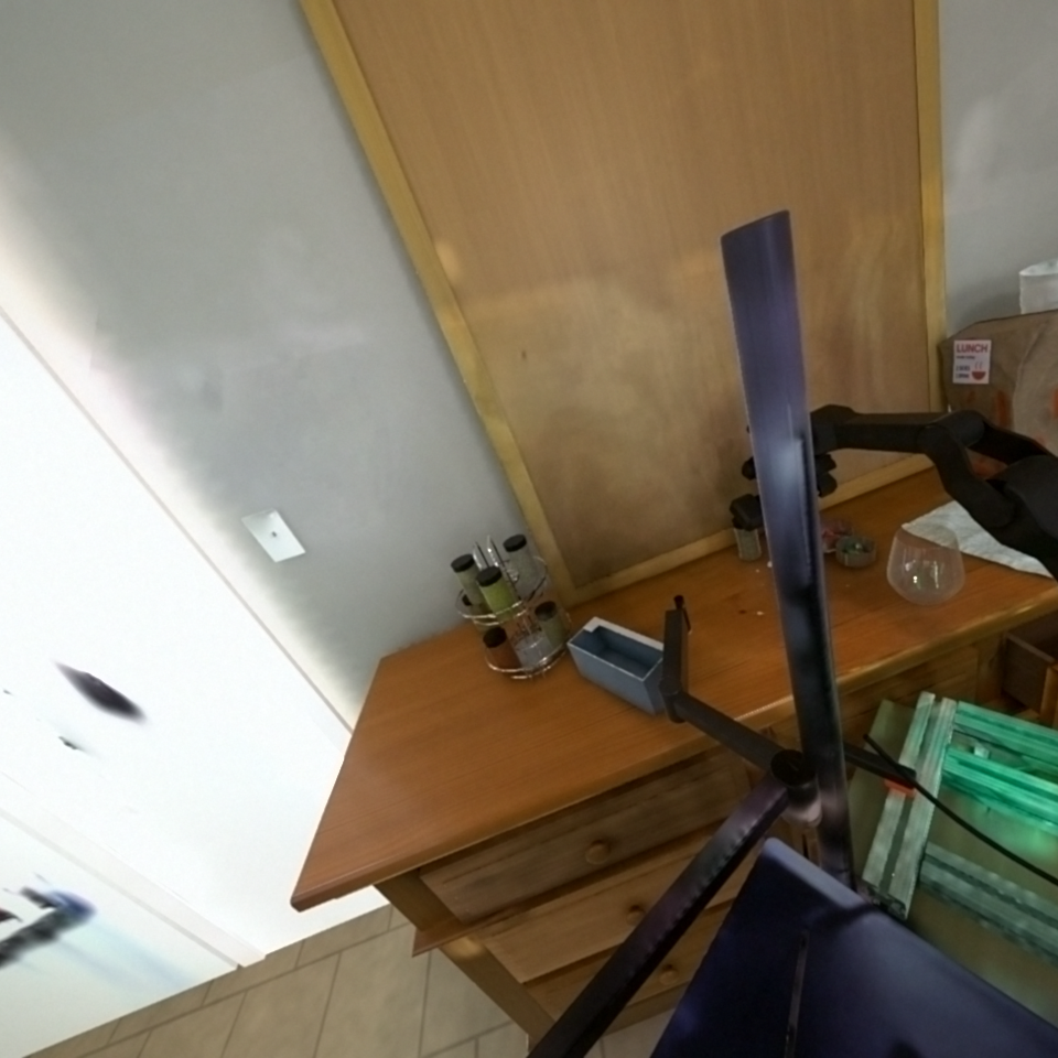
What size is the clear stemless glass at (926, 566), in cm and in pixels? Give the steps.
Physical size ≈ 12.0 cm
Endpoints: (926, 523), (926, 605)
Size in pixels = 605 - 523 = 82 px
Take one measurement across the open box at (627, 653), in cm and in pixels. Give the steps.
Physical size ≈ 10.9 cm
Endpoints: (607, 689), (639, 633)
Size in pixels = √((639 - 607)² + (689 - 633)²) = 64 px
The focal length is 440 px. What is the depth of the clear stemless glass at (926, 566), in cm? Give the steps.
Depth = focal length × physical size / size in pixels = 440 × 12.0 / 82 = 64.4 cm
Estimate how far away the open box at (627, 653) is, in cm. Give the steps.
Depth = focal length × physical size / size in pixels = 440 × 10.9 / 64 = 74.9 cm
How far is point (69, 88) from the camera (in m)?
0.621
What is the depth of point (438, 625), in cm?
105.8
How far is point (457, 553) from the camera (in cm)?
99.5
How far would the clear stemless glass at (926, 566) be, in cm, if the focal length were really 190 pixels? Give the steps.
Depth = focal length × physical size / size in pixels = 190 × 12.0 / 82 = 27.8 cm
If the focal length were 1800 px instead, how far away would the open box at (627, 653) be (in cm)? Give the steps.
Depth = focal length × physical size / size in pixels = 1800 × 10.9 / 64 = 306.6 cm
